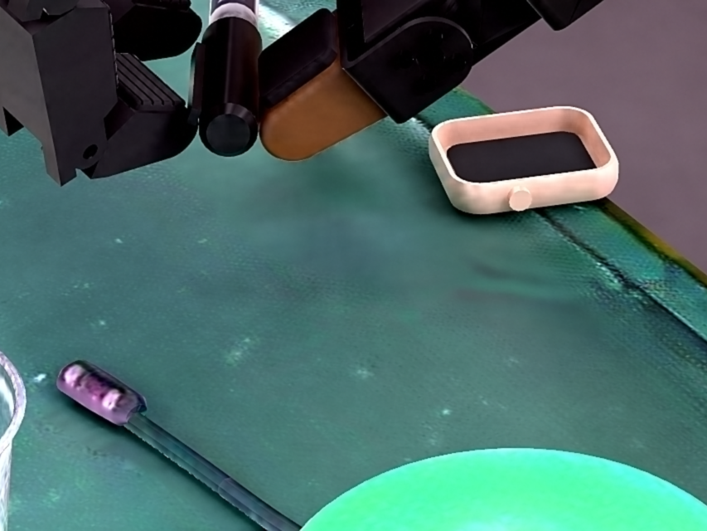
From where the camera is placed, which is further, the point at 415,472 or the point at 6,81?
the point at 6,81

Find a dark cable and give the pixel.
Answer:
(84, 381)

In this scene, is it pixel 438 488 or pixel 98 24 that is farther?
pixel 98 24

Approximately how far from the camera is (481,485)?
1.373ft

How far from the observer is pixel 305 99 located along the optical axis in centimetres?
57.8

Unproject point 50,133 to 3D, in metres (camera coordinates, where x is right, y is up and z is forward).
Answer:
(-0.066, 0.029, 0.556)

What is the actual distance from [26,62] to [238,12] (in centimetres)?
9.8

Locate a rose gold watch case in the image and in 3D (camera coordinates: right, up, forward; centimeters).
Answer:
[473,181], at (3.1, 2.2, 65.5)

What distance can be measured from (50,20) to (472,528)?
0.575 feet

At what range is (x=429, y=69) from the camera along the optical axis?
22.39 inches

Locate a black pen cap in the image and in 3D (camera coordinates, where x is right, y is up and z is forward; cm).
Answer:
[220,119], at (-3.0, 3.3, 57.8)

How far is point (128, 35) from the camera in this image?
1.983ft

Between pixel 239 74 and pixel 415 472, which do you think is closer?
pixel 415 472

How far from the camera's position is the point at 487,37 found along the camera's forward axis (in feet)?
1.865

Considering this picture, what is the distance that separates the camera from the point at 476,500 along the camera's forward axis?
41.5 cm

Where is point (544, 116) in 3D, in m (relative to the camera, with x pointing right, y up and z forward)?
(0.051, 0.039, 0.676)

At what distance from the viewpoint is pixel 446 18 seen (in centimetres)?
56.4

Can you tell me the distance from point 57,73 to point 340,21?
7.5 cm

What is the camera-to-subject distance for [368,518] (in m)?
0.412

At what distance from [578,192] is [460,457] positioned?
0.759 ft
